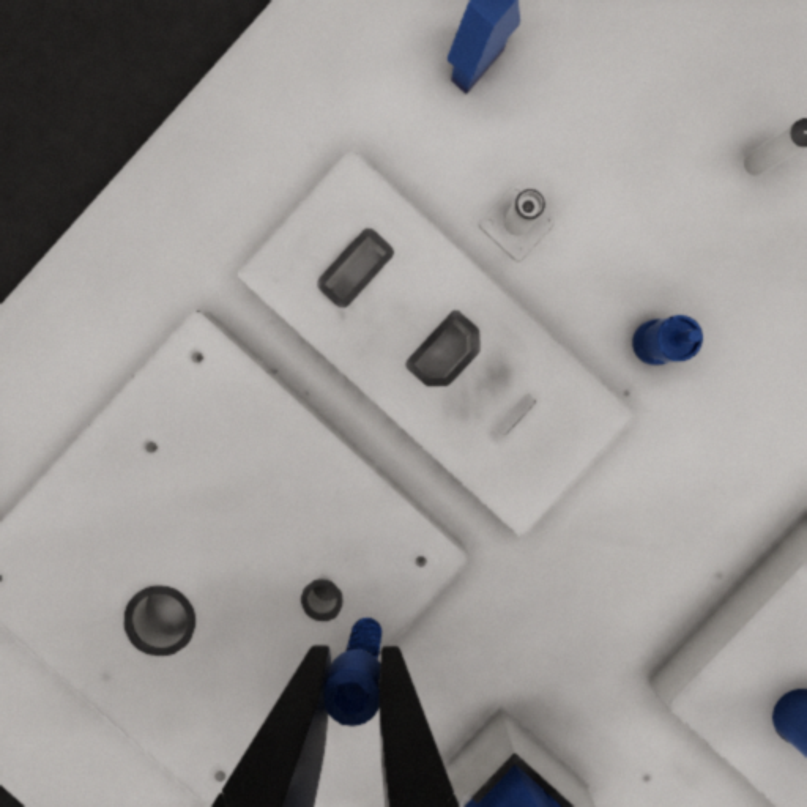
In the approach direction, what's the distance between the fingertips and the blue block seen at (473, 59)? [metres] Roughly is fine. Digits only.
0.09
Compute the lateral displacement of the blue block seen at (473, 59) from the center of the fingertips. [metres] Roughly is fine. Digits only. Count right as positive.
+0.03
